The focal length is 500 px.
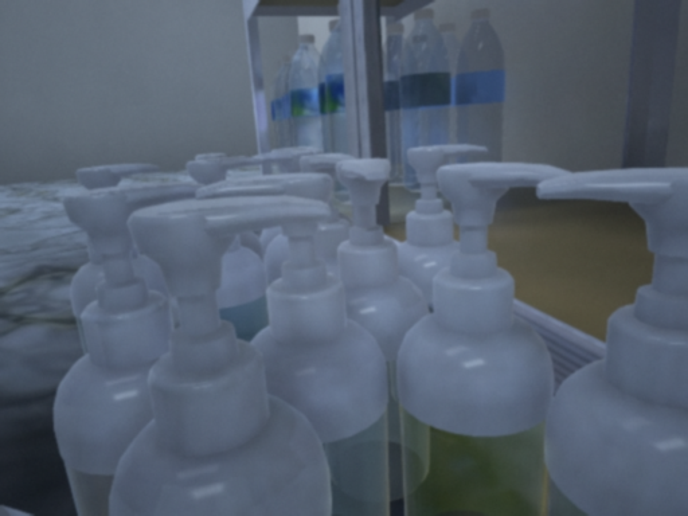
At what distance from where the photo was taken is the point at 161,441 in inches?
4.50

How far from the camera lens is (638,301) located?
12.4 centimetres

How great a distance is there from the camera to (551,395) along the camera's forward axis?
0.165 metres

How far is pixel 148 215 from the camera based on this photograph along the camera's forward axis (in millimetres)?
101

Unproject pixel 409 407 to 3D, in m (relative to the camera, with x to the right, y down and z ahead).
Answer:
(0.022, 0.051, 0.170)

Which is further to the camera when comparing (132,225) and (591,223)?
(591,223)

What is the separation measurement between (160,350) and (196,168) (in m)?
0.143

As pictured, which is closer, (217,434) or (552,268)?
(217,434)

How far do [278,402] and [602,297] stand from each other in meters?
0.257

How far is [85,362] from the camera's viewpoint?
0.530 feet

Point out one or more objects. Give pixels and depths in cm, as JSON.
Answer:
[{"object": "water bottle", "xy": [419, 104], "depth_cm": 76.4}]

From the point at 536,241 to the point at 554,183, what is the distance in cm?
36.4

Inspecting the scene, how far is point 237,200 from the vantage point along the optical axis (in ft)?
0.362

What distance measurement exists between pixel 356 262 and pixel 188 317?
0.357 feet

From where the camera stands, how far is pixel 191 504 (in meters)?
0.104

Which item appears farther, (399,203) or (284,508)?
(399,203)

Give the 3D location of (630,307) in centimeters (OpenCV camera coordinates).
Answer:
(7.7, 1.3, 13.3)

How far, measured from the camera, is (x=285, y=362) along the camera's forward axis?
15.9cm
